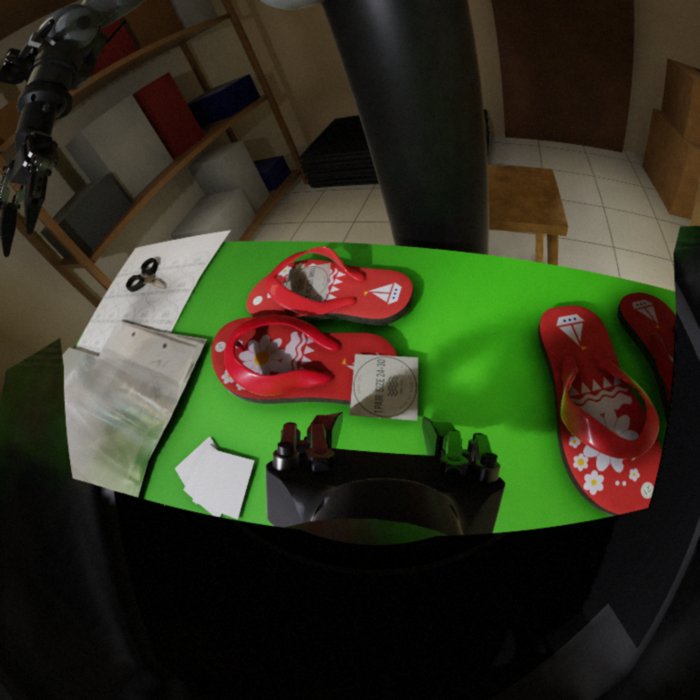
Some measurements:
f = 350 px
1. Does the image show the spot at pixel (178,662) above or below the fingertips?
Below.
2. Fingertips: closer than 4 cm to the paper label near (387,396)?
Yes.
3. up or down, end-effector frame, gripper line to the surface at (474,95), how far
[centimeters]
Up by 27.7 cm.
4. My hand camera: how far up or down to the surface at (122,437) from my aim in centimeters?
Down by 4.5 cm.
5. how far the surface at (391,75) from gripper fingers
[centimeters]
~27.5 cm.
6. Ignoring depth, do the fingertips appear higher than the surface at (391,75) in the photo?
No.
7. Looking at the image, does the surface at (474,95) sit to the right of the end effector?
Yes.
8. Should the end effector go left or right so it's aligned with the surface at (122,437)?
Left.
